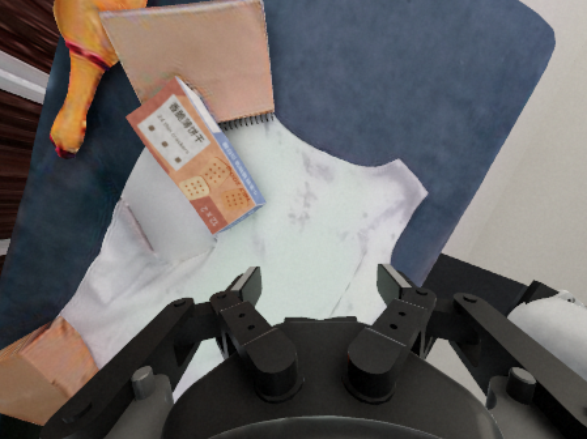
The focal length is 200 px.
How far away does pixel (301, 157) sit from the point where this was shot? Answer: approx. 330 mm
How far away does pixel (191, 41) sit from the point where this was shot? Answer: approx. 286 mm
How far away does the brown spiral notebook at (145, 43) sit from the point where this was shot? Answer: approx. 287 mm
How far away does the rubber chicken at (73, 20) sit from the point where this was shot? Answer: approx. 272 mm
How far away does pixel (254, 114) sit from the point where this was shot? Answer: approx. 318 mm
How far away does pixel (328, 339) sit from the point where this was shot? Answer: approx. 68 mm
Pixel (254, 285) vs pixel (160, 251), which is nearer the lens? Answer: pixel (254, 285)
Camera distance of pixel (127, 261)? Answer: approx. 360 mm
